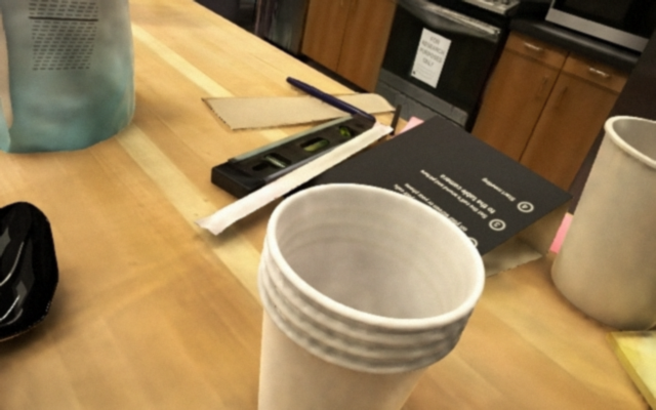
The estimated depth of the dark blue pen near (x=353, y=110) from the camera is 566 millimeters.
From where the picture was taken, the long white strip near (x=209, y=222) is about 328 millimeters away.
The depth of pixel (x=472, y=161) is 402 millimeters.
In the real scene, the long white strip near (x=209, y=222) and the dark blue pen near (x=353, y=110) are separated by 290 millimeters, point to point.
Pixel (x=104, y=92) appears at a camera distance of 400 millimeters.
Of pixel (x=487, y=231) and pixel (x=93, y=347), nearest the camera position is pixel (x=93, y=347).
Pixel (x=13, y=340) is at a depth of 239 millimeters.
